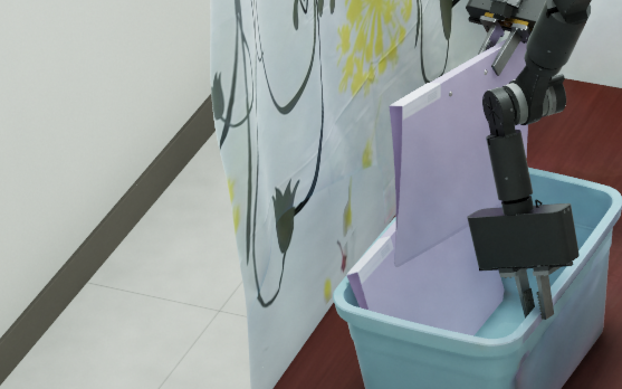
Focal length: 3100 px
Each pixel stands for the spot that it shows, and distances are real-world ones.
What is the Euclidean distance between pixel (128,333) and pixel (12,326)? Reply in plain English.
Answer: Measured in 3D, the distance from pixel (128,333) to pixel (12,326) is 0.23 meters.
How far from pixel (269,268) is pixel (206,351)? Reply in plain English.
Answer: The direct distance between pixel (206,351) and pixel (269,268) works out to 1.42 meters.
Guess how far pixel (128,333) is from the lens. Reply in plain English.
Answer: From the viewpoint of this photo, pixel (128,333) is 5.88 meters away.
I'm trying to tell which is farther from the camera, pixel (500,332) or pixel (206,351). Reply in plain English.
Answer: Comparing pixel (500,332) with pixel (206,351), the object at greater depth is pixel (206,351).
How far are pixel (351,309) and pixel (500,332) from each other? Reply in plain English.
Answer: The vector from pixel (351,309) to pixel (500,332) has a length of 0.37 meters.
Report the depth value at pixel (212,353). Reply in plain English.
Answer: Pixel (212,353) appears at a camera distance of 5.80 meters.
